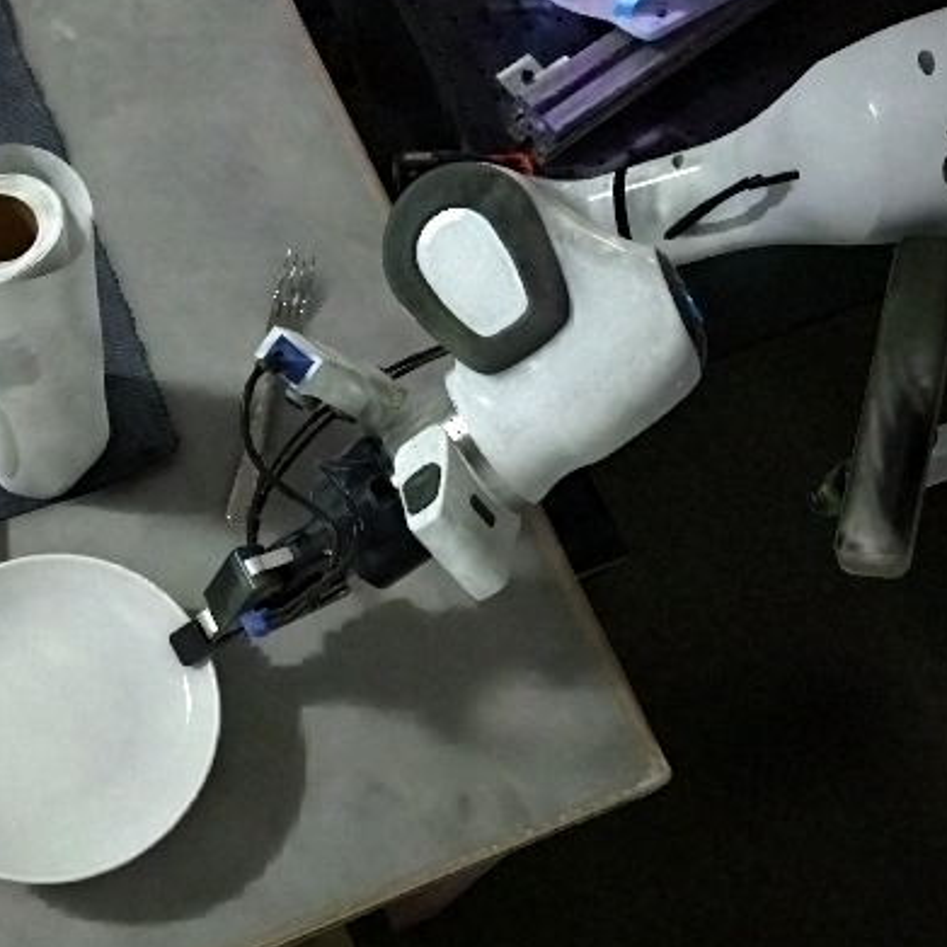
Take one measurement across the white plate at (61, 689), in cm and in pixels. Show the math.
True size ≈ 19.5 cm
Edges: (49, 554), (49, 883)
Size in the image = 883 − 554 = 329 px
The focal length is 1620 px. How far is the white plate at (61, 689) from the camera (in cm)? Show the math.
Depth = focal length × true size / size in the image = 1620 × 19.5 / 329 = 96.0 cm
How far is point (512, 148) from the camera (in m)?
1.20
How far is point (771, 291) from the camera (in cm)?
119.4
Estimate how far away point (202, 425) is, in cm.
108.5
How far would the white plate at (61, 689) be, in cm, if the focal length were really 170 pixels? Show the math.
Depth = focal length × true size / size in the image = 170 × 19.5 / 329 = 10.1 cm
